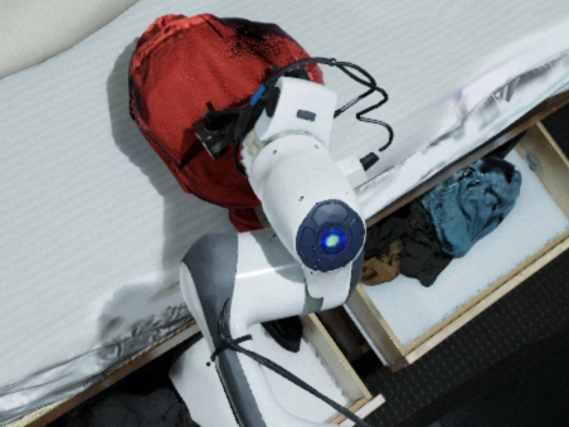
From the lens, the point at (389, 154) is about 1.2 meters away.
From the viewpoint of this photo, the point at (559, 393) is 1.9 meters away.
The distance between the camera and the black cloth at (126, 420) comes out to 1.6 meters.
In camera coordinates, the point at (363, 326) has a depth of 1.8 meters.
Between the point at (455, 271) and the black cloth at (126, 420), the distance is 0.8 meters.
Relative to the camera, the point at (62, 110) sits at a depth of 1.2 meters.
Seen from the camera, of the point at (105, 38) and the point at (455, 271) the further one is the point at (455, 271).
